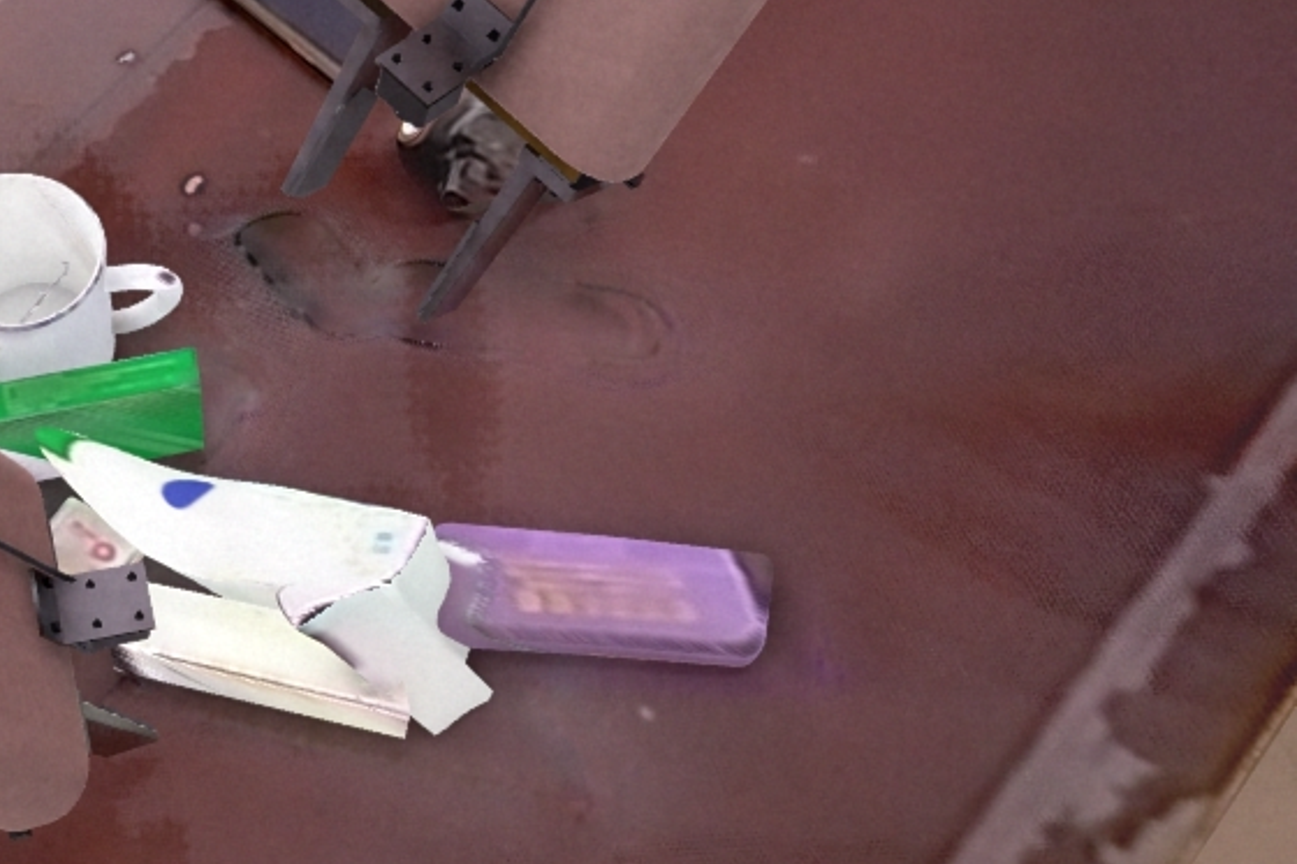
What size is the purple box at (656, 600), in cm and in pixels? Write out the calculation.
Physical span ≈ 15.5 cm
Endpoints: (449, 584), (768, 610)
Span in the image = √((768 − 449)² + (610 − 584)²) = 320 px
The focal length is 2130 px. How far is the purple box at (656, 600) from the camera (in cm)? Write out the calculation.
Depth = focal length × physical span / span in the image = 2130 × 15.5 / 320 = 103.2 cm
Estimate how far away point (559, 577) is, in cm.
102.7
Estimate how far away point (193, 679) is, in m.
1.006
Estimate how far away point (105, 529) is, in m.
1.025
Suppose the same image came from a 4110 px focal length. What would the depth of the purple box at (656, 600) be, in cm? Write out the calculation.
Depth = focal length × physical span / span in the image = 4110 × 15.5 / 320 = 199.1 cm
